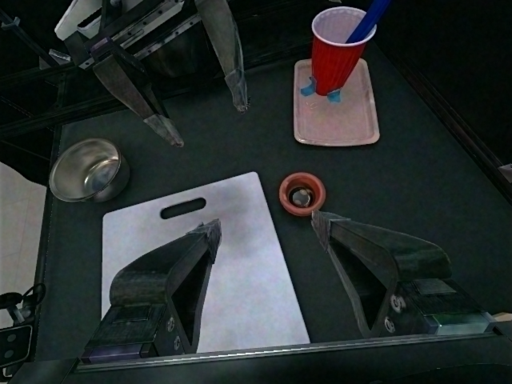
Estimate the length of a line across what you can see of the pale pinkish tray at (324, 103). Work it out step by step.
Actual size ≈ 22.9 cm
Opposite edges: (333, 8), (337, 146)
Size in pixels = √((337 − 333)² + (146 − 8)²) = 138 px
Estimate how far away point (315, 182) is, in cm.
31.5
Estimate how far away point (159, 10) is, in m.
0.155
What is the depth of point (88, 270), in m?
0.328
